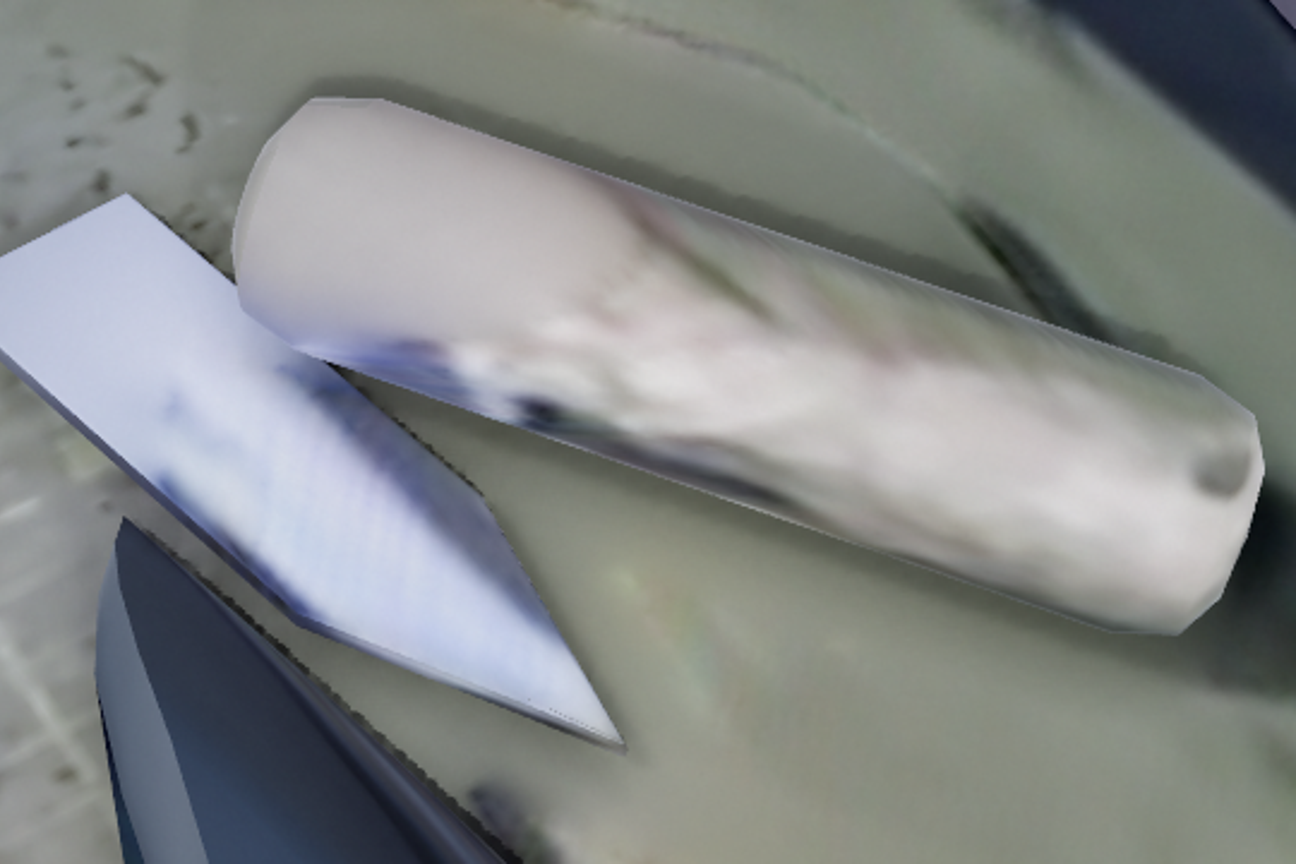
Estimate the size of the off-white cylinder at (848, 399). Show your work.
Physical span ≈ 13.4 cm
Edge pixels: (242, 194), (1247, 535)
Span in pixels = √((1247 − 242)² + (535 − 194)²) = 1061 px
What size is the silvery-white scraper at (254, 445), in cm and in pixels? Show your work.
Physical span ≈ 10.7 cm
Edge pixels: (21, 246), (613, 753)
Span in pixels = √((613 − 21)² + (753 − 246)²) = 779 px
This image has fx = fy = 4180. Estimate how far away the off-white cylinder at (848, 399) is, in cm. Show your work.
Distance = focal length × physical span ÷ span in pixels = 4180 × 13.4 ÷ 1061 = 52.8 cm
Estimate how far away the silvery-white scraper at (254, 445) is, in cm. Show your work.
Distance = focal length × physical span ÷ span in pixels = 4180 × 10.7 ÷ 779 = 57.4 cm
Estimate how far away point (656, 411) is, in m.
0.53
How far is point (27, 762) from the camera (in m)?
0.53
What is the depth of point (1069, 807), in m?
0.53
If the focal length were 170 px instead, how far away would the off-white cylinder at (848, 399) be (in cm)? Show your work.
Distance = focal length × physical span ÷ span in pixels = 170 × 13.4 ÷ 1061 = 2.1 cm
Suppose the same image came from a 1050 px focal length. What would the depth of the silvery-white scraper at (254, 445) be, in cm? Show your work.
Distance = focal length × physical span ÷ span in pixels = 1050 × 10.7 ÷ 779 = 14.4 cm
